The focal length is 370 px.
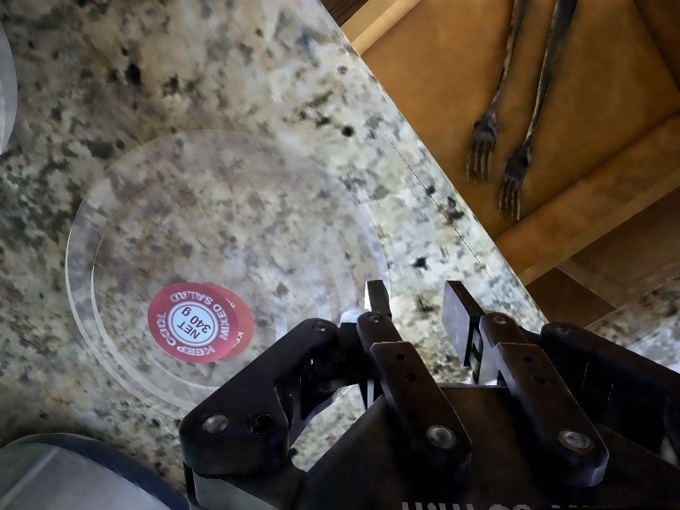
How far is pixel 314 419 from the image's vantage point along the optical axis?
0.282 meters

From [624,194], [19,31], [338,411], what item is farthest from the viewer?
[624,194]

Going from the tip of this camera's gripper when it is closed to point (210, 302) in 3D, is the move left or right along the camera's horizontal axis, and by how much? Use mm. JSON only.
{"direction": "left", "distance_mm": 106}

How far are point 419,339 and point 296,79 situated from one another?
18.3 centimetres

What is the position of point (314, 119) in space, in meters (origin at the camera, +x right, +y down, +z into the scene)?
(-0.015, -0.078, 0.213)

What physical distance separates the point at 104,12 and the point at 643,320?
382 millimetres

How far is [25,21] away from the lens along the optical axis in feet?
0.661

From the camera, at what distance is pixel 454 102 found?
359 millimetres

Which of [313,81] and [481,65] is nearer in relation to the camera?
[313,81]

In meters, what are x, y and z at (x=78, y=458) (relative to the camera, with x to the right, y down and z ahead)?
(-0.185, 0.144, 0.260)

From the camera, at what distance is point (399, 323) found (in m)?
0.253

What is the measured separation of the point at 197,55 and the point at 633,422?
0.815 ft

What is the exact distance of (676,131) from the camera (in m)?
0.331

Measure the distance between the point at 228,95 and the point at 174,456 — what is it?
0.278m

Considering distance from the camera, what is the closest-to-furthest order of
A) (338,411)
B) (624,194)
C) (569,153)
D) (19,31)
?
(19,31) → (338,411) → (624,194) → (569,153)

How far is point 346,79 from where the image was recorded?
0.673 ft

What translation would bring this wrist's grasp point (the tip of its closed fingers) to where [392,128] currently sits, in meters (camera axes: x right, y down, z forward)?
(-0.003, -0.095, 0.041)

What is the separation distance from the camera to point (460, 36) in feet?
1.120

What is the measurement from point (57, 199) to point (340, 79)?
192 millimetres

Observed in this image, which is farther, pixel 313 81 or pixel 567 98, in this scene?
pixel 567 98

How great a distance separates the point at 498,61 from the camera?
1.138ft

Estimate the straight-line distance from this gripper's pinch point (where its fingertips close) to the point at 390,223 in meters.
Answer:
0.071

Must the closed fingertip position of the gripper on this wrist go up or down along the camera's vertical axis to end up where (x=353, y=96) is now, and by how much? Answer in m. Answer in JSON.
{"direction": "up", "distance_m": 0.111}

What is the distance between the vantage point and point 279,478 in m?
0.077

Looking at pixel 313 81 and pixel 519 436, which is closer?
pixel 519 436

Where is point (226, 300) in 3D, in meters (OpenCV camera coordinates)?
(-0.064, 0.026, 0.206)

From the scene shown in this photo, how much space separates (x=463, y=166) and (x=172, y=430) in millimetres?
358
